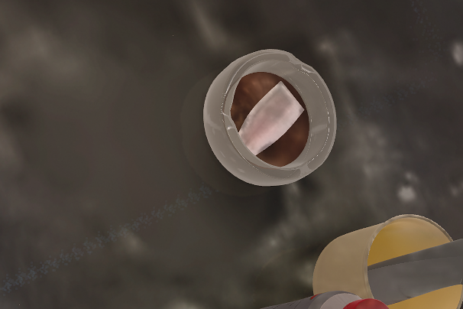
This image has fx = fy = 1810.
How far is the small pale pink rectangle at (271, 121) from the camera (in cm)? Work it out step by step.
True size ≈ 3.2 cm
Opposite edges: (255, 105), (283, 133)
Size in the image = √((283 - 255)² + (133 - 105)²) = 40 px
Depth = focal length × true size / size in the image = 1810 × 3.2 / 40 = 144.8 cm
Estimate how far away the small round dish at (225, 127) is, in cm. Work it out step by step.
True size ≈ 10.4 cm
Opposite edges: (239, 58), (300, 178)
Size in the image = √((300 - 239)² + (178 - 58)²) = 135 px
Depth = focal length × true size / size in the image = 1810 × 10.4 / 135 = 139.4 cm
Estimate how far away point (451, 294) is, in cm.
140.1
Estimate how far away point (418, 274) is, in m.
1.353
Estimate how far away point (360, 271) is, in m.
1.364
